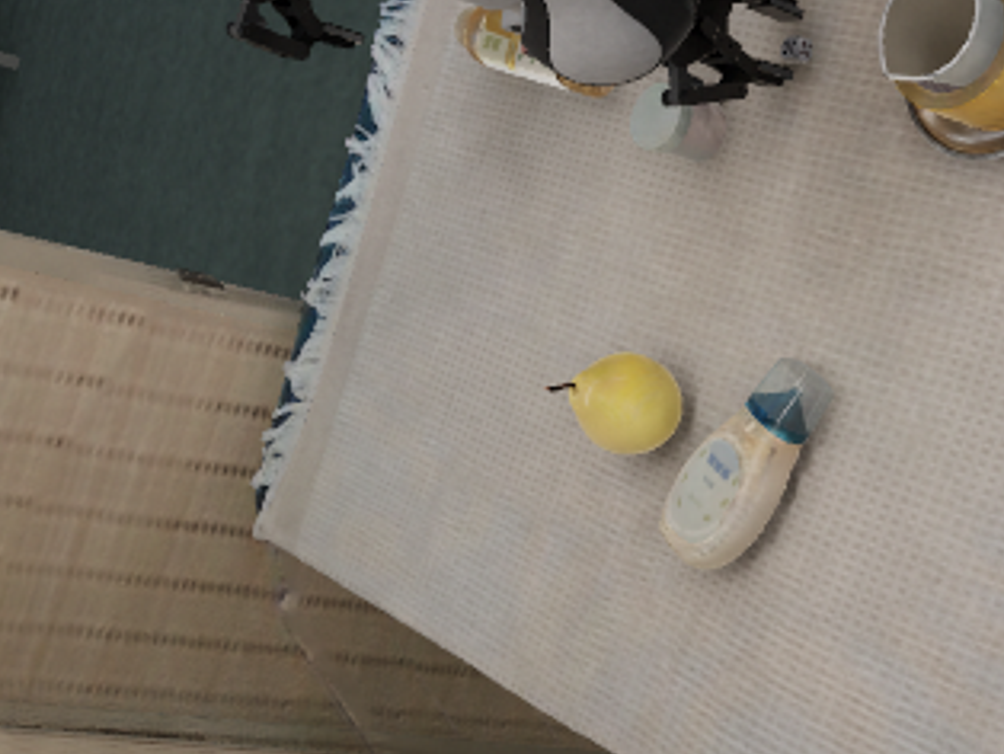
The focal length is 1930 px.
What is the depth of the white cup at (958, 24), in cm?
118.6
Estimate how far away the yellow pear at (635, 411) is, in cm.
141.2
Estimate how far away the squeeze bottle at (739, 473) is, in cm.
139.2
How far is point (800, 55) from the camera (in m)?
1.378
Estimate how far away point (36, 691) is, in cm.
195.0
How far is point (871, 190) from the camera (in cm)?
132.0
